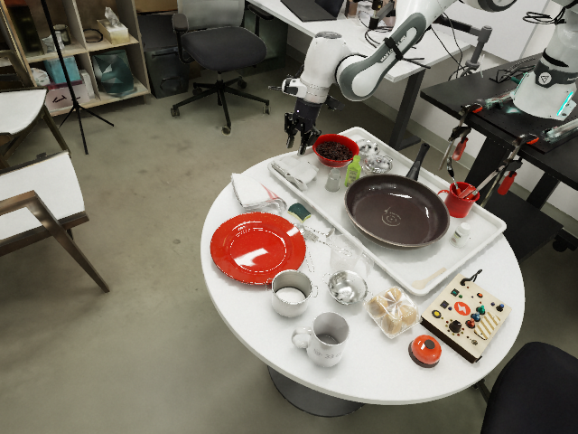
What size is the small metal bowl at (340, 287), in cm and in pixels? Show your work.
Actual span ≈ 9.1 cm
Edge pixels: (338, 271), (356, 303)
Apparent span = √((356 - 338)² + (303 - 271)²) = 37 px
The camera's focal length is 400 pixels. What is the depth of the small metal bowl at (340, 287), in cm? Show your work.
Depth = focal length · actual span / apparent span = 400 · 9.1 / 37 = 98.4 cm
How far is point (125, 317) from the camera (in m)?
1.723
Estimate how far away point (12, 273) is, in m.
1.832
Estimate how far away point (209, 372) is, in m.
1.584
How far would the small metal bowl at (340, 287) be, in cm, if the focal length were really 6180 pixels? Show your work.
Depth = focal length · actual span / apparent span = 6180 · 9.1 / 37 = 1519.9 cm
